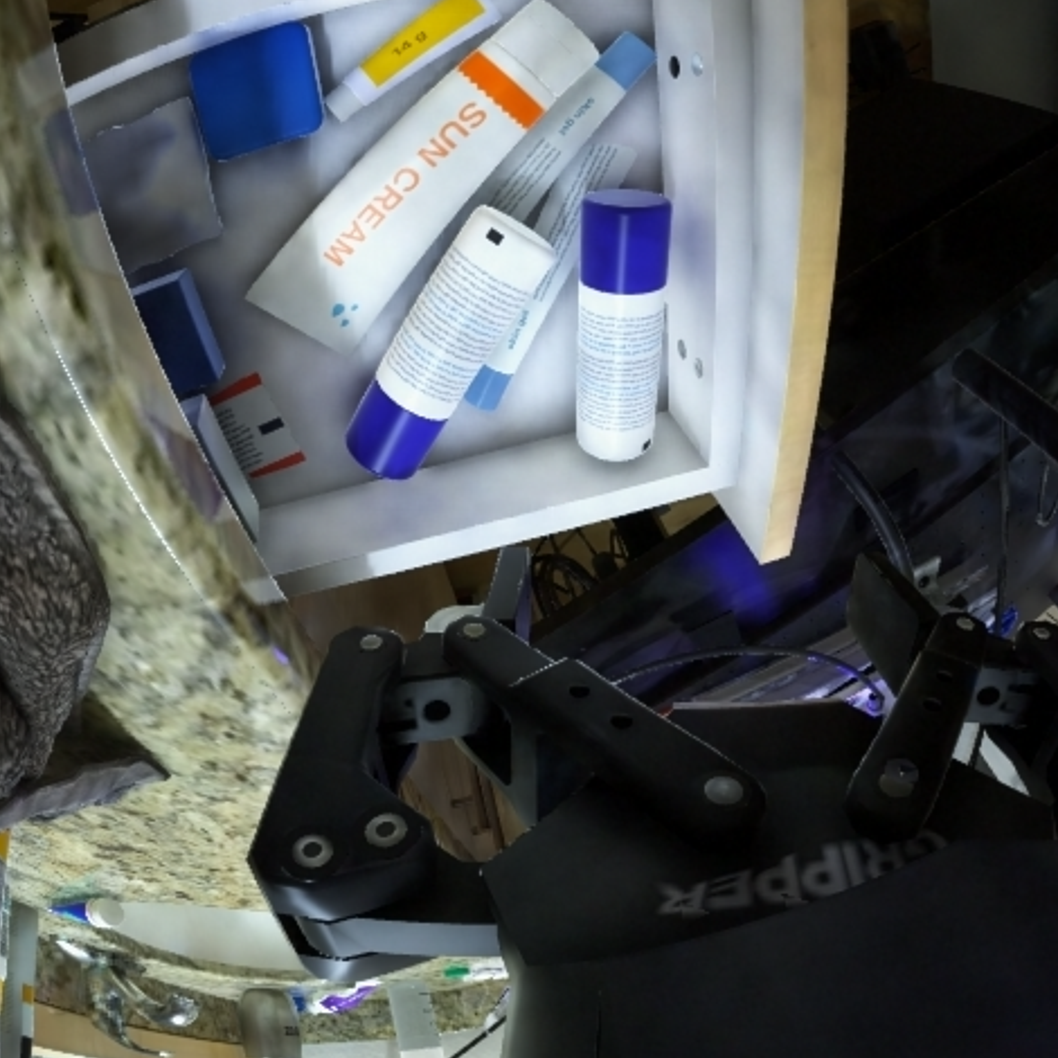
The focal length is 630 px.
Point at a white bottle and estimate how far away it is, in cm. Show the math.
Location: (613, 428)
Endpoints: (578, 369), (659, 375)
Size in pixels = sqrt((659 - 578)^2 + (375 - 369)^2) = 81 px
Real size ≈ 3.5 cm
Depth = focal length * real size / size in pixels = 630 * 3.5 / 81 = 27.2 cm
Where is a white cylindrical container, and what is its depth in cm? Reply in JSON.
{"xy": [482, 284], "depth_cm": 22.0}
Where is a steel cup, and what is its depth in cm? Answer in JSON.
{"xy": [264, 1023], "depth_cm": 52.9}
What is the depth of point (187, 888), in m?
0.306
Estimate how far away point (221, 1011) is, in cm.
61.2
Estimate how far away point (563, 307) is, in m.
0.272
